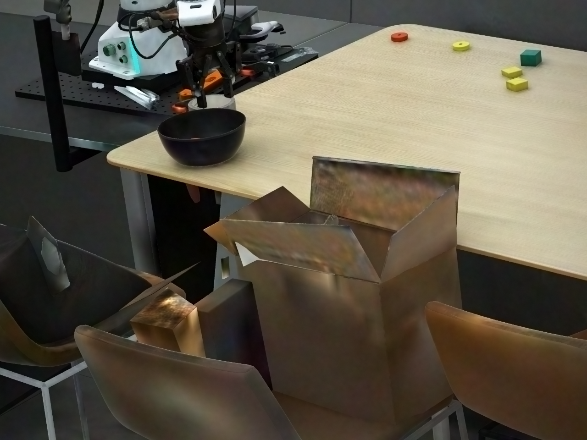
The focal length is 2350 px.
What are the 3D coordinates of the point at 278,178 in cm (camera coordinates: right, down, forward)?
(-2.8, -7.6, 434.9)

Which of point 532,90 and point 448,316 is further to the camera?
point 532,90

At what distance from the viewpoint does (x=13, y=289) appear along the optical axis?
4.31 meters

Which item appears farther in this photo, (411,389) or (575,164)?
(575,164)

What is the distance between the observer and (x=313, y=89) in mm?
4801

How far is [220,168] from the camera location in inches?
174.61

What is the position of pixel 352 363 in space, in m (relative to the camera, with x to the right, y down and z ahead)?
(0.099, 0.240, 3.932)

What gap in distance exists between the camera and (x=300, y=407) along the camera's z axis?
13.303 ft

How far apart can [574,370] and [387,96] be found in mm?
1204

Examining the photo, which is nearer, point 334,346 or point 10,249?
point 334,346

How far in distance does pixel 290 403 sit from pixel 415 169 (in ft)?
1.51

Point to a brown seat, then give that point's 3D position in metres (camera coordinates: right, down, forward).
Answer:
(16, 350), at (-0.505, 0.237, 4.277)

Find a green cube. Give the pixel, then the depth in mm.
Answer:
[528, 56], 4769 mm

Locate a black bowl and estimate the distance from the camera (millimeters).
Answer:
(214, 122), 4561 millimeters

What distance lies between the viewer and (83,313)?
441.8 centimetres

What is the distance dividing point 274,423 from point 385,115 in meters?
1.08

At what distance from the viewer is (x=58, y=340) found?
4399 mm

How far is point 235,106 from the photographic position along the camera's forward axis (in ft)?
15.25

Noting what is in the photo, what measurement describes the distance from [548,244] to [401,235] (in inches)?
11.07

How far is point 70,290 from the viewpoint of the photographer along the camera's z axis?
4.39 m

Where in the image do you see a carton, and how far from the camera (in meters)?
(359, 374), 3.930 meters
